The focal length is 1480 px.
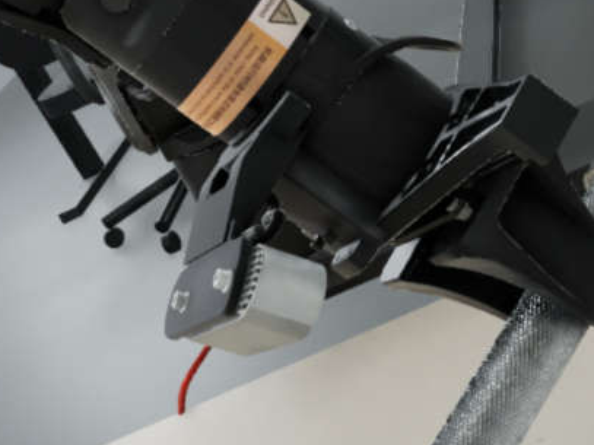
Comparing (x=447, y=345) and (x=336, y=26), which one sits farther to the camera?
(x=447, y=345)

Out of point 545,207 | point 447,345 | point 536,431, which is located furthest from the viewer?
point 447,345

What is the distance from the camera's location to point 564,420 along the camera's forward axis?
647 millimetres

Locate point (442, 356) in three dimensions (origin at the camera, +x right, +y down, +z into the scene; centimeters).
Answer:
(7.5, 6.9, 76.1)

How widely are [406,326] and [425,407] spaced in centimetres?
9.9

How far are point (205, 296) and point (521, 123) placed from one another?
11.1cm

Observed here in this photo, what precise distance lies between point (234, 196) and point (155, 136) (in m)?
0.356

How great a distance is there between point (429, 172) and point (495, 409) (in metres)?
0.082

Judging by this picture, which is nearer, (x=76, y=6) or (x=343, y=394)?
(x=76, y=6)

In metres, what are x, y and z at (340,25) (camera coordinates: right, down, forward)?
(0.014, -0.064, 0.480)

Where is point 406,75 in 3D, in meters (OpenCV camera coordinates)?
(0.036, -0.048, 0.484)

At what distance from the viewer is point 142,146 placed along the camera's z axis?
80.6 cm

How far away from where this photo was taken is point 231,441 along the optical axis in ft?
2.629

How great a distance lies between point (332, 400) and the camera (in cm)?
78.2

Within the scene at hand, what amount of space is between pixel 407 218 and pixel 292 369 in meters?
0.383

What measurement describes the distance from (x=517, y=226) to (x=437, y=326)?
30.8cm

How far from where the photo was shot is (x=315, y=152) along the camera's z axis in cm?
47.4

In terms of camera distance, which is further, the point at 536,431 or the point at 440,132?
the point at 536,431

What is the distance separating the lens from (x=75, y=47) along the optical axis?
481mm

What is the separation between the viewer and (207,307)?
1.478ft

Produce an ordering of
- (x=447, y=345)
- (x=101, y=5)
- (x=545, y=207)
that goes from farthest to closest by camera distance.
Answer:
(x=447, y=345) → (x=545, y=207) → (x=101, y=5)

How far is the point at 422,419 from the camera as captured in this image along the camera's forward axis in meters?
0.714

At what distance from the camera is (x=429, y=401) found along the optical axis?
72.5cm
